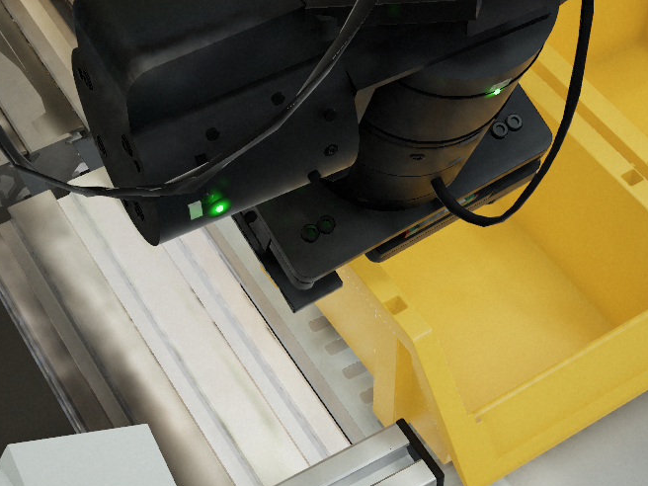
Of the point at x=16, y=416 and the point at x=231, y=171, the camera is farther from the point at x=16, y=416.
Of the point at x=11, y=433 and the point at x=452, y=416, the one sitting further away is the point at x=11, y=433.
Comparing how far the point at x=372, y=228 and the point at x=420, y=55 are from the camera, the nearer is the point at x=420, y=55.
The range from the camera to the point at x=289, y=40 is 14.7 inches.
